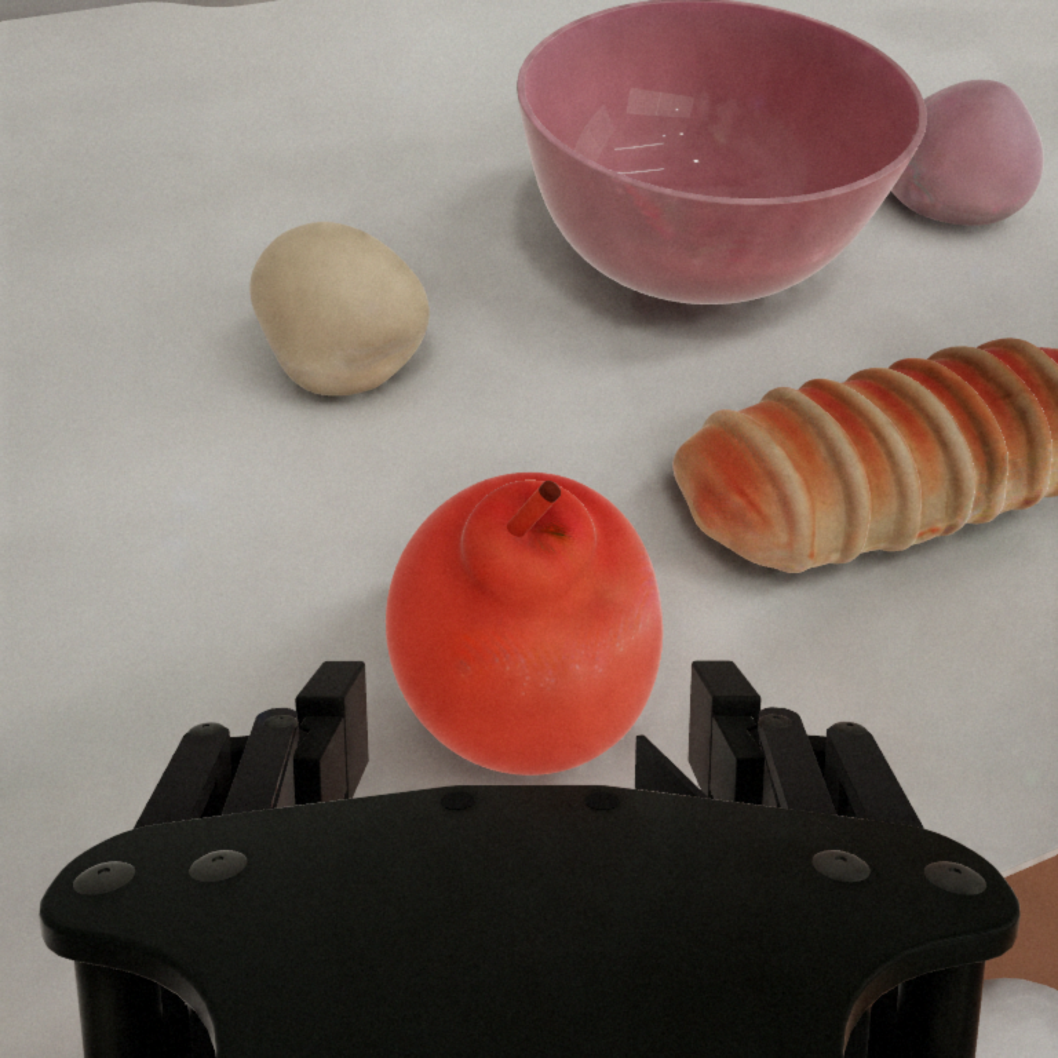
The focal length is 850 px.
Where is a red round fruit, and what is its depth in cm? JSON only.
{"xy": [469, 626], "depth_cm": 18.7}
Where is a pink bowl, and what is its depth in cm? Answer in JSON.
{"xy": [769, 174], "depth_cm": 37.8}
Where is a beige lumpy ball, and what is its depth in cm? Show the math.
Location: (336, 301)
Edge pixels: (270, 242), (398, 370)
Size in the image = √((398 - 270)² + (370 - 242)²) = 181 px
Actual size ≈ 6.1 cm
Depth = focal length × actual size / size in the image = 850 × 6.1 / 181 = 28.6 cm
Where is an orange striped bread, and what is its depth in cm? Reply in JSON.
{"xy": [756, 496], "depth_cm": 25.0}
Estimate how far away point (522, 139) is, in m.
0.43
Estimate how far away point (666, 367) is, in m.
0.33
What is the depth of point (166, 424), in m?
0.31
